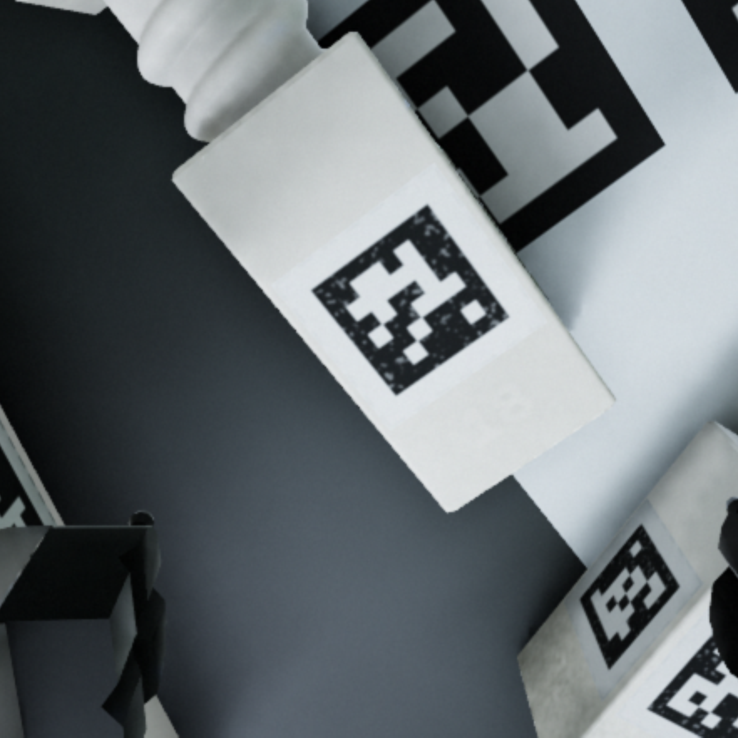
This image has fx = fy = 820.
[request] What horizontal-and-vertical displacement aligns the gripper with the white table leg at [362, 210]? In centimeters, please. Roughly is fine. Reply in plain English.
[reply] For a straight-on approach to the white table leg at [362, 210], shift the end effector 1 centimeter left and 3 centimeters up.
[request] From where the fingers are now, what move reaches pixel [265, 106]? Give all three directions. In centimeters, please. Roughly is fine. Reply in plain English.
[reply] Along the gripper's own axes, pixel [265, 106] is offset from the fingertips by 2 centimeters left, 5 centimeters up and 3 centimeters forward.
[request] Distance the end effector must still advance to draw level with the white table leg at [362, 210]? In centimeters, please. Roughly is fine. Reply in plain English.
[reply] Along the tool axis, the white table leg at [362, 210] sits beyond the tool tip by 3 centimeters.
